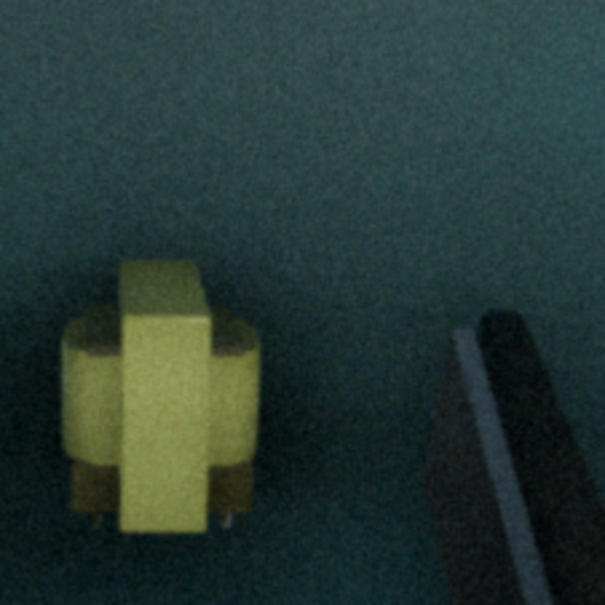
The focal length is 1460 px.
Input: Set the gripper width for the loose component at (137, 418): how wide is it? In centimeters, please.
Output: 1.9 centimeters
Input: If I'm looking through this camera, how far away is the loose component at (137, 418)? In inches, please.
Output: 5.1 inches
